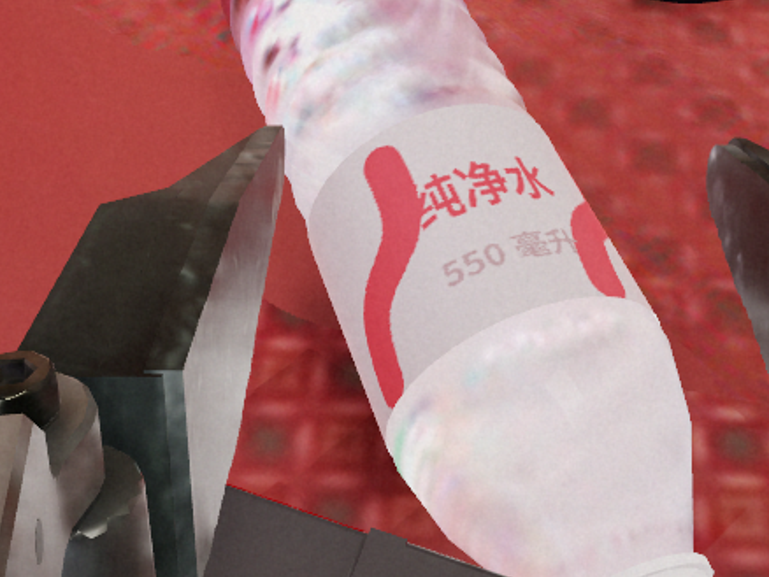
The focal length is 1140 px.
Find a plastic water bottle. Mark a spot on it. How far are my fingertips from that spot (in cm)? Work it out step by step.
Where the fingertips would meet: at (496, 154), depth ≈ 13.6 cm
Plastic water bottle: at (576, 495), depth ≈ 20.3 cm
Forward = object depth − fingertip depth = 20.3 − 13.6 = 6.7 cm
Right of the fingertips ≈ 1.9 cm
Down from the fingertips ≈ 5.9 cm
Distance = √(forward² + right² + down²) = √(6.7² + 1.9² + 5.9²) = 9.1 cm
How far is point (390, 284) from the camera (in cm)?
23.1
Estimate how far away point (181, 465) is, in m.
0.081
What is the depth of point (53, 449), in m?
0.067
